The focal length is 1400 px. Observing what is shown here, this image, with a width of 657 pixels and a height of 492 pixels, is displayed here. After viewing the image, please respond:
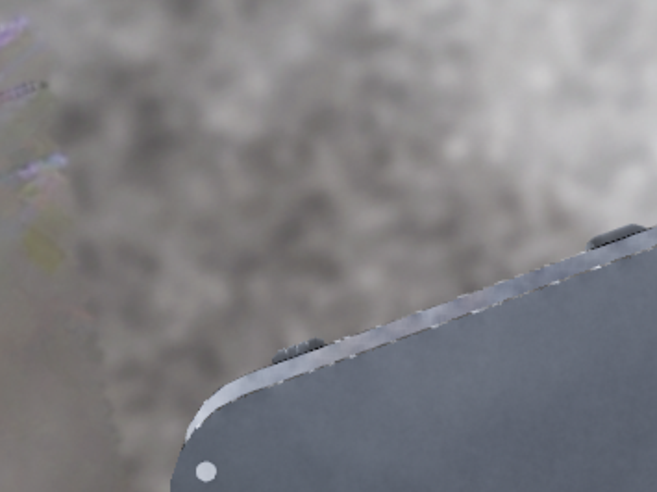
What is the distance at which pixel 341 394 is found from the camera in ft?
2.87

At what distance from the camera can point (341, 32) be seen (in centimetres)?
123.8

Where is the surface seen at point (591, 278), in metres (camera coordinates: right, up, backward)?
(0.165, -0.020, -0.875)

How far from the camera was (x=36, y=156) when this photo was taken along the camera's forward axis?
123.4 cm

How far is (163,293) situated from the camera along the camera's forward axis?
1.24 metres

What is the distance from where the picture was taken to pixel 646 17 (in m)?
1.25

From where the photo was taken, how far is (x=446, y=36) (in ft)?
4.07

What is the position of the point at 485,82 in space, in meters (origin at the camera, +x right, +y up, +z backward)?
(0.140, 0.146, -1.245)

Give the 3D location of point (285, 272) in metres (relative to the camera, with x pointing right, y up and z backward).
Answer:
(-0.037, -0.024, -1.247)

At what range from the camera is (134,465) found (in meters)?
1.25

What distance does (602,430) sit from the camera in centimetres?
88.0

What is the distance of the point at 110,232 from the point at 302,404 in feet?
1.38

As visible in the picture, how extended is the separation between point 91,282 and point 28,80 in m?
0.18

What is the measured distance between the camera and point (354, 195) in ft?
4.09
